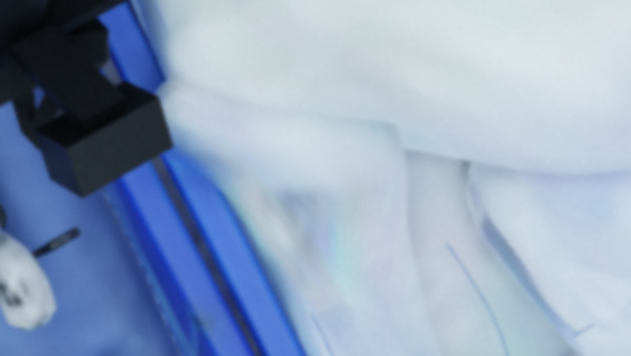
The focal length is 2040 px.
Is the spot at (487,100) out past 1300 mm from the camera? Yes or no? No.
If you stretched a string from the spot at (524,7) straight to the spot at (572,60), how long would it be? Approx. 34 mm.
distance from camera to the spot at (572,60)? Approx. 908 mm.
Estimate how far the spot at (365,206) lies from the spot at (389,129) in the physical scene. Approx. 39 mm.
